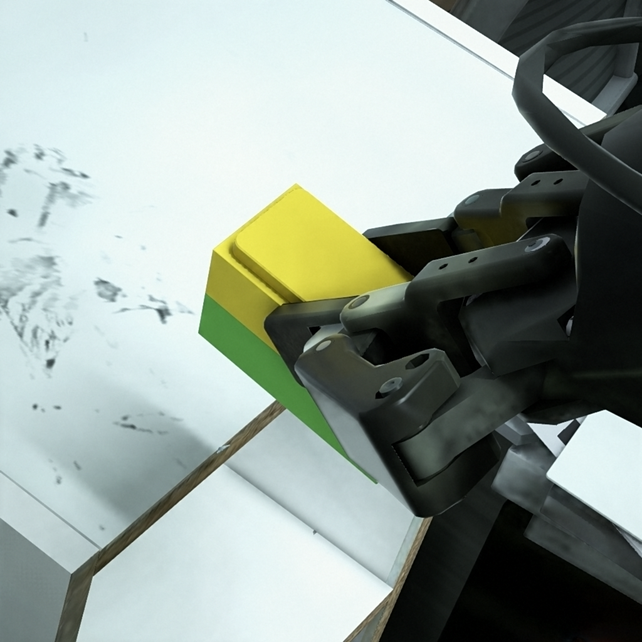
Input: Compute the depth of the spot at [19, 624] in camera coordinates. (in m)
Output: Its depth is about 0.599 meters.
Input: The spot at [538, 466] or the spot at [341, 555], farther from camera?
Output: My answer is the spot at [538, 466].
Input: State how much farther from the camera the spot at [252, 629] is than the spot at [463, 81]. (in m)
Output: 0.171 meters, approximately.
Input: How far into the scene is the spot at [589, 80], counting from the camera? (in m)
Output: Around 2.202 meters.
Input: Camera-to-spot at [81, 108] range? (in m)
Output: Its depth is about 0.709 meters.
